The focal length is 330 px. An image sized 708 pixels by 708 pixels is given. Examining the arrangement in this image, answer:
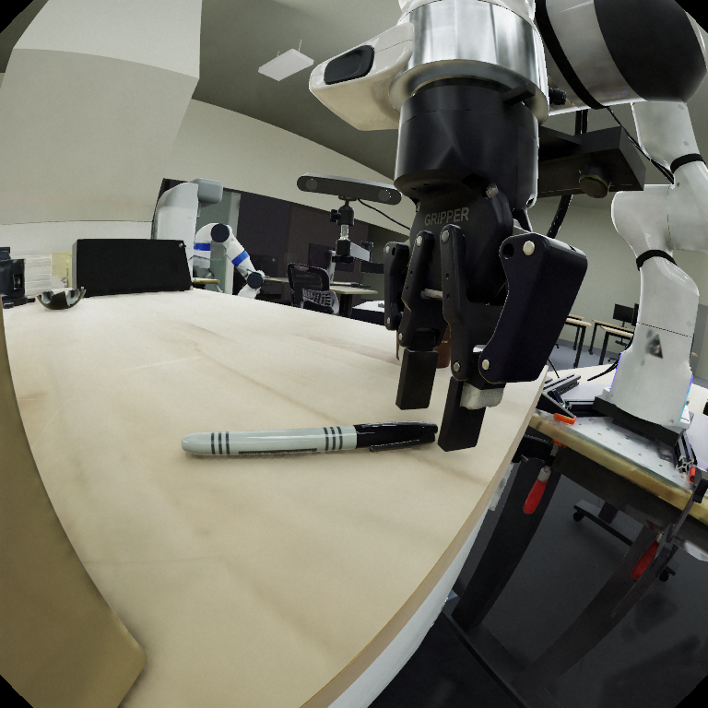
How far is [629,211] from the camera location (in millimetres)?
372

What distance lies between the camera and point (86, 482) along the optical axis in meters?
0.100

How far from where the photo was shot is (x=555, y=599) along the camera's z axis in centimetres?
78.2

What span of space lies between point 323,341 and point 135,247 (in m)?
0.655

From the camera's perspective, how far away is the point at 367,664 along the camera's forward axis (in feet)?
0.244

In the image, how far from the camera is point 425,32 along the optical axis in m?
0.099

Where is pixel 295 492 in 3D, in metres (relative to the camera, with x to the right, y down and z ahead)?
(-0.024, 0.058, 0.127)

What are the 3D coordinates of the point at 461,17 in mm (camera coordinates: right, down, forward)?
(49, -154, 88)

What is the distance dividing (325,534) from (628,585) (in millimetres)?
594

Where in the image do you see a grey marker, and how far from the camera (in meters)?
[335,437], 0.157 meters

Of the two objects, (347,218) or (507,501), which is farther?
(507,501)

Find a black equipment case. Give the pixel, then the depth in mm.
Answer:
(170, 268), 788 mm

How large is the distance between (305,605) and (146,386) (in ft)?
0.643

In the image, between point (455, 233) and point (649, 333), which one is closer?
point (455, 233)

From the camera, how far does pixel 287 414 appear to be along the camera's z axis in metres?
0.198

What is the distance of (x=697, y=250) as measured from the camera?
291 mm

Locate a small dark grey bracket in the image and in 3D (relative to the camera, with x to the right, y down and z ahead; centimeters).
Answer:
(70, 300), at (-60.2, -11.4, 51.0)

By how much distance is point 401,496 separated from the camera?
13.1cm

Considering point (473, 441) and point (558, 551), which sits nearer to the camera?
point (473, 441)

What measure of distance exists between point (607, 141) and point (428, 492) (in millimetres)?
206
